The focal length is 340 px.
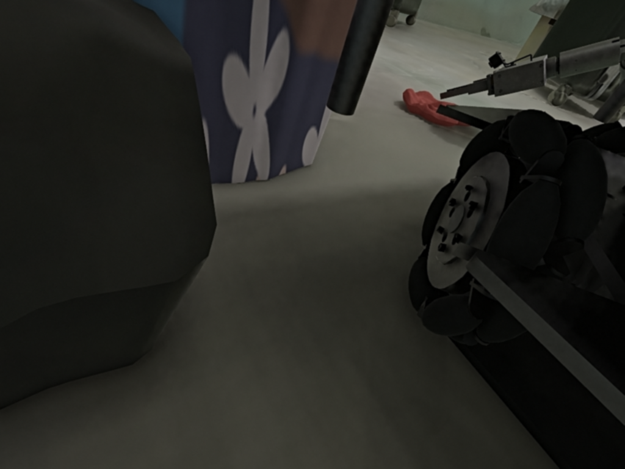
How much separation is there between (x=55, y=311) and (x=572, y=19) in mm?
1809

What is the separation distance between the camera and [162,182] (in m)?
0.16

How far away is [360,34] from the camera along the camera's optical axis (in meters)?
0.19

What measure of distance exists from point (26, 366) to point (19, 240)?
6.2 cm

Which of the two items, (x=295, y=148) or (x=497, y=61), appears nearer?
(x=295, y=148)

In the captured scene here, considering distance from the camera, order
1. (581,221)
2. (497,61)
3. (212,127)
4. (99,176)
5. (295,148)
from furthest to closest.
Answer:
(497,61) → (295,148) → (212,127) → (581,221) → (99,176)

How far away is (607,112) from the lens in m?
0.46

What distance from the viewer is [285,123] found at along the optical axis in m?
0.34

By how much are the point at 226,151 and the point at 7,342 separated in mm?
236

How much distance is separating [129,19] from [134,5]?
1.8 centimetres

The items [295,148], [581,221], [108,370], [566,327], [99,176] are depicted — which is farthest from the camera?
[295,148]

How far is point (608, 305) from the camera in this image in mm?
143

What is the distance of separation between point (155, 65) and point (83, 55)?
37 mm

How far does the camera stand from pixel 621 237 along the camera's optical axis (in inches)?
7.79

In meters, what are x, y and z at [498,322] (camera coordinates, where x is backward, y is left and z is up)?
(-0.198, -0.110, -0.052)

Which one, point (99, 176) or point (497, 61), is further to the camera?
point (497, 61)

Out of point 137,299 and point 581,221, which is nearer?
point 137,299

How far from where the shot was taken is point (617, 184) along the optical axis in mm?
273

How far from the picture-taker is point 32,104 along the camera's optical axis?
147 mm

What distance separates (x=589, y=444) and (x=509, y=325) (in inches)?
5.20

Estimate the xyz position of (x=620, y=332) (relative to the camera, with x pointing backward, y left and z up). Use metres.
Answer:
(-0.131, -0.120, -0.038)

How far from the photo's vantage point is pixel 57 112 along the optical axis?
15.0 cm

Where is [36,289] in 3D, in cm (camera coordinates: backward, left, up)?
(-12.9, 10.7, -2.1)
